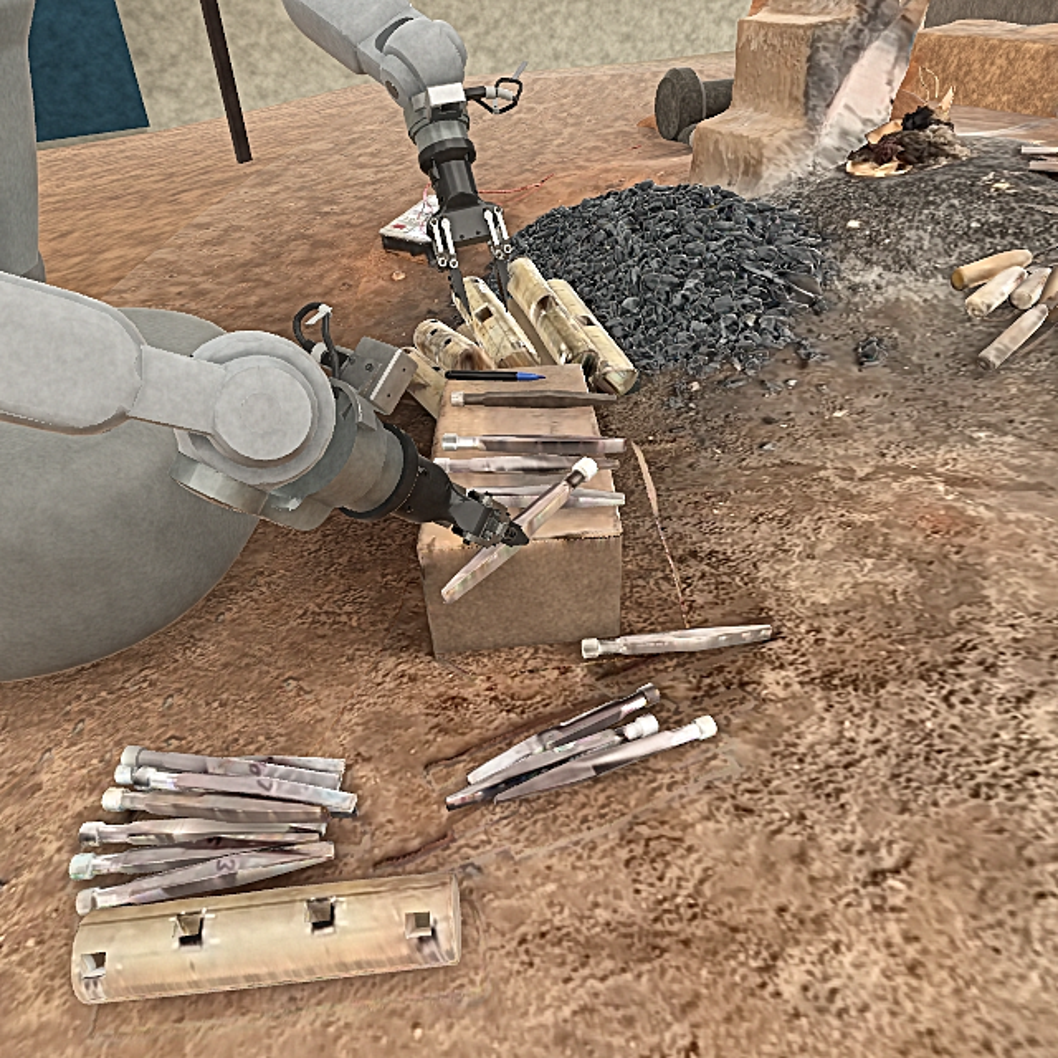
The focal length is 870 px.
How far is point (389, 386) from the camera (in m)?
0.567
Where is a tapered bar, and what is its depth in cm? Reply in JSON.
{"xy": [582, 473], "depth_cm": 81.9}
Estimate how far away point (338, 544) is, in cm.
112.1
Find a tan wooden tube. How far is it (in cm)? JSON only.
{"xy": [390, 926], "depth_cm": 61.7}
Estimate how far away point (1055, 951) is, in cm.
62.2
